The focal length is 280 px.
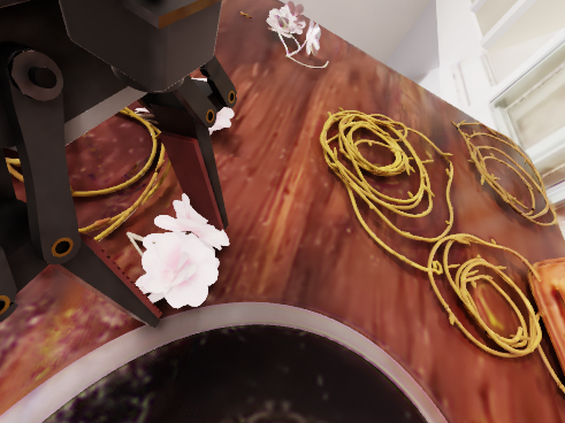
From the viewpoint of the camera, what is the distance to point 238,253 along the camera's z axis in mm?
199

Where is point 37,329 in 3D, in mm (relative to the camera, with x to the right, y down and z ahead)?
(-123, 59, 139)

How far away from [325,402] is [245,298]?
79mm

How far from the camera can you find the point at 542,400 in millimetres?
233

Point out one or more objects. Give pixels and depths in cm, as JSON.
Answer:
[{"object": "large yellow wire coil", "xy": [357, 115], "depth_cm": 32.5}, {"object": "loose pink blossom sprig", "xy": [282, 17], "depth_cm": 34.7}, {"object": "pink blossom sprigs", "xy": [188, 264], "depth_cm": 16.0}]

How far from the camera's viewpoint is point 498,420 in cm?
20.9

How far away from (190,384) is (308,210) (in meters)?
0.15

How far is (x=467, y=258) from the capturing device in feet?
0.95

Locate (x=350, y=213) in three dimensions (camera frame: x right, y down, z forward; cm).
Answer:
(6.3, 0.2, 26.0)

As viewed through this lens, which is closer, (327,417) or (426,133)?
(327,417)

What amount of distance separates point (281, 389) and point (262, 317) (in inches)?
1.63

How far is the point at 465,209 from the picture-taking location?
33.4cm

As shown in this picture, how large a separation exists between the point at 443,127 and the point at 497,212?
0.15m

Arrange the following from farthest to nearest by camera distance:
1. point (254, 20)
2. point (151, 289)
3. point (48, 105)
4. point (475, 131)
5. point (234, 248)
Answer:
point (475, 131) → point (254, 20) → point (234, 248) → point (151, 289) → point (48, 105)

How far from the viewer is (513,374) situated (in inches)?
9.29

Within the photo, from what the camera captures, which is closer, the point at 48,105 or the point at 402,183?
the point at 48,105

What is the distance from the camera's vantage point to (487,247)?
1.024ft

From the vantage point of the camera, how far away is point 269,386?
0.536ft
